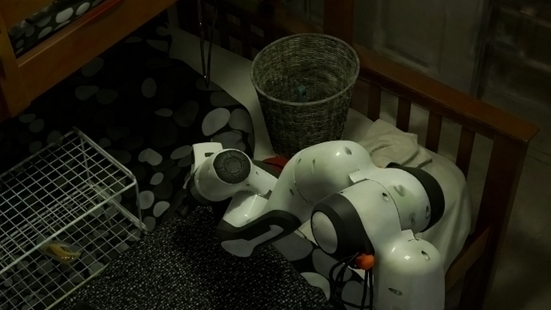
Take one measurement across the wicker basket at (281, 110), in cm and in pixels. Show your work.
Actual size ≈ 25.6 cm
Edge pixels: (260, 106), (357, 76)
Apparent size = sqrt((357 - 260)^2 + (106 - 76)^2) = 102 px
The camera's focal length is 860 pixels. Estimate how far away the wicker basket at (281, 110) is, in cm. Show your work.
Distance from the camera = focal length * actual size / apparent size = 860 * 25.6 / 102 = 215.8 cm
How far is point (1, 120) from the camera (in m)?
1.657
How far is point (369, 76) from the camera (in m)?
2.413
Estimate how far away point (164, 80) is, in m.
2.552
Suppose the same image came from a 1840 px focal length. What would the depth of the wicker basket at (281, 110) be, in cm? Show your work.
Distance from the camera = focal length * actual size / apparent size = 1840 * 25.6 / 102 = 461.8 cm
